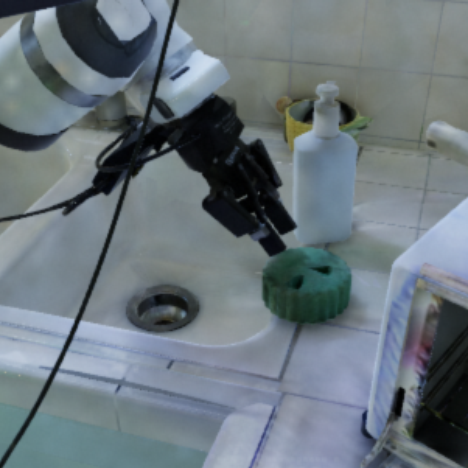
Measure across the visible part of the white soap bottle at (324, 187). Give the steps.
Actual size ≈ 7.5 cm
Edges: (293, 187), (354, 187)
Size in pixels = 354 − 293 = 61 px
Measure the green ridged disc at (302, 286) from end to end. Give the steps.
Actual size ≈ 9.7 cm
Edges: (262, 286), (351, 286)
Size in pixels = 351 − 262 = 89 px
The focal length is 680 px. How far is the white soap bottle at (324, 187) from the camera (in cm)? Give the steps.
Distance = focal length × actual size ÷ size in pixels = 680 × 7.5 ÷ 61 = 83.6 cm
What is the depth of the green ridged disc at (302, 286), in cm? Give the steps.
Distance = focal length × actual size ÷ size in pixels = 680 × 9.7 ÷ 89 = 74.1 cm
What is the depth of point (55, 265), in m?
0.996
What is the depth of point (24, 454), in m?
0.778
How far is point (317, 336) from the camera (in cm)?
72.8
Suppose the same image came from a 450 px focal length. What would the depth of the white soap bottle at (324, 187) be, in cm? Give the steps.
Distance = focal length × actual size ÷ size in pixels = 450 × 7.5 ÷ 61 = 55.3 cm
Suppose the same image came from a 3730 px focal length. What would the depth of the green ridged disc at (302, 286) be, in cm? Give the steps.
Distance = focal length × actual size ÷ size in pixels = 3730 × 9.7 ÷ 89 = 406.5 cm
